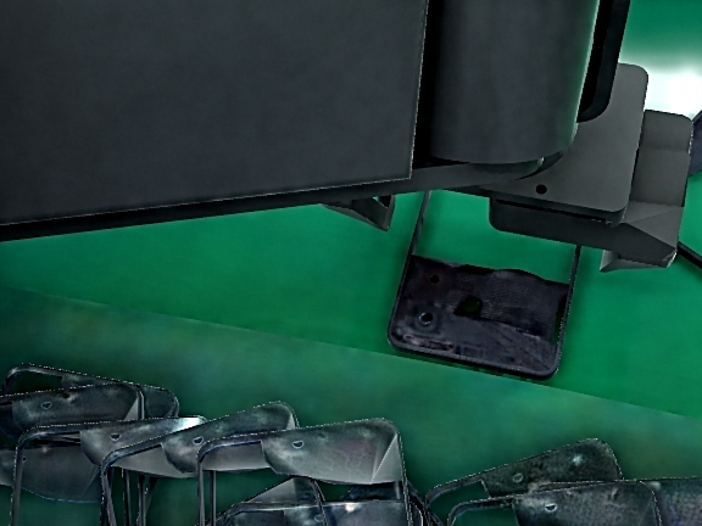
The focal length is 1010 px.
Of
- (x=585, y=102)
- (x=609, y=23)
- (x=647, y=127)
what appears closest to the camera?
(x=609, y=23)

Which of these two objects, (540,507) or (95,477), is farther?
(95,477)

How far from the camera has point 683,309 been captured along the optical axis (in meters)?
0.452

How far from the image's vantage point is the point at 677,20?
52.9cm

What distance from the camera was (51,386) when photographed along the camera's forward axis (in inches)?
17.75

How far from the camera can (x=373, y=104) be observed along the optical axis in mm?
226

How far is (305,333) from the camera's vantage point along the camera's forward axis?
465 millimetres

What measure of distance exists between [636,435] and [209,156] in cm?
26.4

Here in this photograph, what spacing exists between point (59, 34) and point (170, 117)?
0.028 m

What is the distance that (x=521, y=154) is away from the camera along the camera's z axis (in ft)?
0.817

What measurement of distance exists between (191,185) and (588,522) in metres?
0.226

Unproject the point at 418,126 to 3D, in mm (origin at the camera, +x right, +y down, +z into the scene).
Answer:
(17, -34, 248)

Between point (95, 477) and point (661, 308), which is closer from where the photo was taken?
point (95, 477)

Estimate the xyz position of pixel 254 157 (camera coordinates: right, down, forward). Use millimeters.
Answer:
(-21, -23, 222)

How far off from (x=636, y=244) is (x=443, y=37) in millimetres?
168

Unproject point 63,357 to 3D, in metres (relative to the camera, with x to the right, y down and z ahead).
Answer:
(-0.129, 0.043, 0.457)

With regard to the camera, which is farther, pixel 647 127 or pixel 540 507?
pixel 647 127

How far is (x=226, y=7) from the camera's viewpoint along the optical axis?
7.99 inches

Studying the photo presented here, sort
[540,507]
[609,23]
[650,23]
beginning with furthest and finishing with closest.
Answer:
[650,23] → [540,507] → [609,23]

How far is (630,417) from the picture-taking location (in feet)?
1.372

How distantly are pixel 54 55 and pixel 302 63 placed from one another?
2.00 inches

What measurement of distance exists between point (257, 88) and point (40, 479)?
272mm

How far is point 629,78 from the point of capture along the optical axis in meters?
0.379
